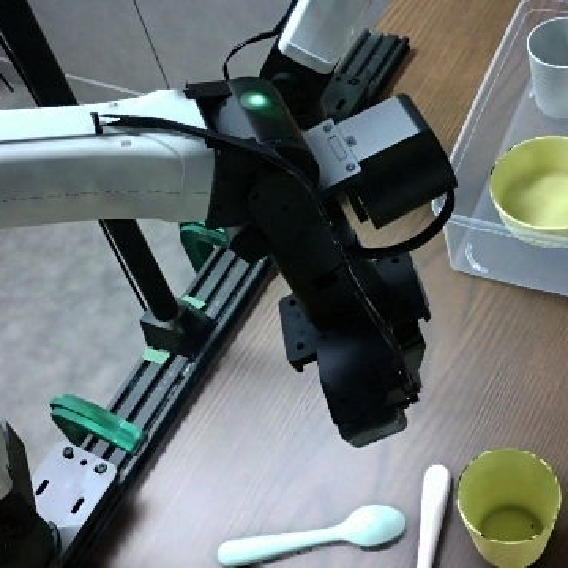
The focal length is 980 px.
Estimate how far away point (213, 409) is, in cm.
91.3
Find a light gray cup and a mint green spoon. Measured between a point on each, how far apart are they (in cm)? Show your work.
Light gray cup: pixel (567, 38), depth ≈ 103.0 cm
Mint green spoon: pixel (376, 516), depth ≈ 80.9 cm
Offset across the image ≈ 50.0 cm
Depth offset = 103.0 - 80.9 = 22.1 cm
Distance = sqrt(offset across the image^2 + depth offset^2) = sqrt(50.0^2 + 22.1^2) = 54.7 cm
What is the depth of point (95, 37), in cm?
213.4
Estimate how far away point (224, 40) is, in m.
1.930
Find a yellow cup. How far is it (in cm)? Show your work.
Position in the image: (502, 496)
Opposite edges: (486, 451), (538, 556)
Size in pixels = sqrt((538 - 486)^2 + (556 - 451)^2) = 117 px
True size ≈ 8.9 cm
Depth = focal length * true size / size in pixels = 980 * 8.9 / 117 = 74.5 cm
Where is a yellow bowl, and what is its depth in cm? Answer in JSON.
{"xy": [541, 175], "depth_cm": 99.6}
